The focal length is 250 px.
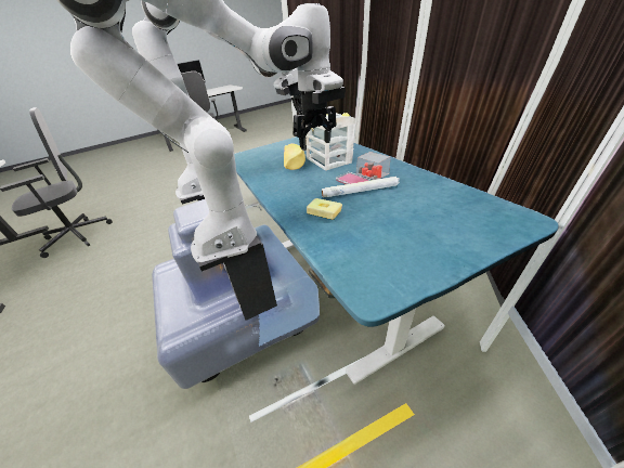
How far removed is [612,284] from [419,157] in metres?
0.974

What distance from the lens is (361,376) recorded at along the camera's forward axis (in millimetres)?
1173

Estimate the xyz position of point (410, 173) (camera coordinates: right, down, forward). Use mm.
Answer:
(397, -255, 1163)

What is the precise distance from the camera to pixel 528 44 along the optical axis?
1074 mm

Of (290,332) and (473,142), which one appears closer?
(290,332)

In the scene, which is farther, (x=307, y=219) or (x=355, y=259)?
(x=307, y=219)

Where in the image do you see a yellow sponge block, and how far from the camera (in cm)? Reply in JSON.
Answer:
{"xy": [333, 208], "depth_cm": 91.6}

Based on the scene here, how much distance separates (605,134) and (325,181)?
79.9 centimetres

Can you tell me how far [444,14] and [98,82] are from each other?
1374 millimetres

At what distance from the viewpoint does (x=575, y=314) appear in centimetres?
85.5

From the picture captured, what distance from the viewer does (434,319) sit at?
1.400m

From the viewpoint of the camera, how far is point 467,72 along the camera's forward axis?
121.9 centimetres

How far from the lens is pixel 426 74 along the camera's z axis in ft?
4.370

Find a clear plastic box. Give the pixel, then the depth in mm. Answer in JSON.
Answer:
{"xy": [381, 164], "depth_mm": 1108}

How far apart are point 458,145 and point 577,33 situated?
19.63 inches

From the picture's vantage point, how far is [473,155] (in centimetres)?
135.5

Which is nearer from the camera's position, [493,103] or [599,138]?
[599,138]

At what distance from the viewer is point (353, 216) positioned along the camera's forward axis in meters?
0.930

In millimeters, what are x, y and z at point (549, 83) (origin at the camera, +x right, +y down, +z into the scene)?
(842, -545, 1059)
